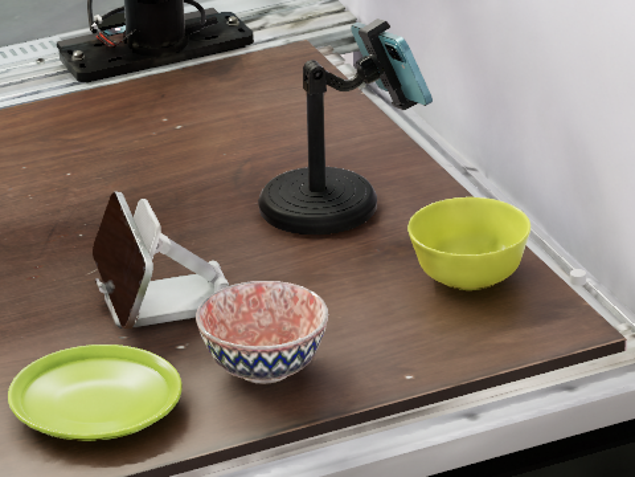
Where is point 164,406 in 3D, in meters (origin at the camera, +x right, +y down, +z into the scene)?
(-0.132, 0.145, 2.919)

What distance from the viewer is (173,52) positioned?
3539mm

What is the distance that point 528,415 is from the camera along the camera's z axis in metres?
2.953

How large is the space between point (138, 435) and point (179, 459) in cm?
5.4

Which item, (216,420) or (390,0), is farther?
(390,0)

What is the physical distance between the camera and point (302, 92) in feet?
11.411

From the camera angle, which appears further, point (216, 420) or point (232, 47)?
point (232, 47)

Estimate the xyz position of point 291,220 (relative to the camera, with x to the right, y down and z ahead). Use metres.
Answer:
(-0.025, -0.017, 3.210)

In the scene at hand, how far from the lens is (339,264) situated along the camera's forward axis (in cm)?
316.0

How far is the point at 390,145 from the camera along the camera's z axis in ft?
11.050

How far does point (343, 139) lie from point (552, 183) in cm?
23.6

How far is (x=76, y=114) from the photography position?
11.322 feet

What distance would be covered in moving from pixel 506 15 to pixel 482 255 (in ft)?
1.052

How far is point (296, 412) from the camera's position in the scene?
293.4 cm

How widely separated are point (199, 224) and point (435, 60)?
0.366 metres

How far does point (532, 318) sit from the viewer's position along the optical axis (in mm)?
3060

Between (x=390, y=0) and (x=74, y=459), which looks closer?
(x=74, y=459)
